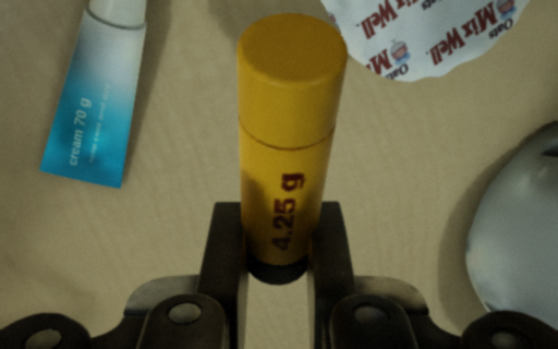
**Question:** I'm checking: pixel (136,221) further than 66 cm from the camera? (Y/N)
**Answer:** N

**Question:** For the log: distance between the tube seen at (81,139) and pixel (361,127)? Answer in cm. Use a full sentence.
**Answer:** The 3D distance between the tube seen at (81,139) and pixel (361,127) comes to 17.3 cm.

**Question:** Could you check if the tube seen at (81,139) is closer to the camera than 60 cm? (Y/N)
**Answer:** Y

